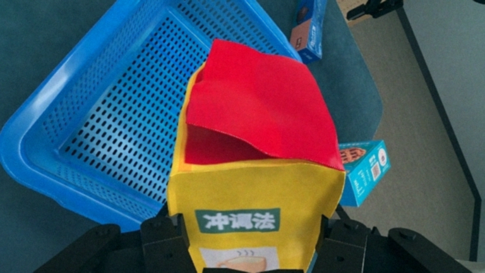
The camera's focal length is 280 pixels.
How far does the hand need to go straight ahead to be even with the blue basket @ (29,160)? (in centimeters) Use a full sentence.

The fingertips would come level with the blue basket after a forward move of 6.4 centimetres.

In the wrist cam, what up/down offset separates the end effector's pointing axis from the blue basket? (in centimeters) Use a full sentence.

On the wrist cam picture, the blue basket is away from where the fingers aim, vertically, by 0.5 centimetres up.

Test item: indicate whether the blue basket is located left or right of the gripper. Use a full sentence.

To bring the tool in line with the blue basket, nudge it left.

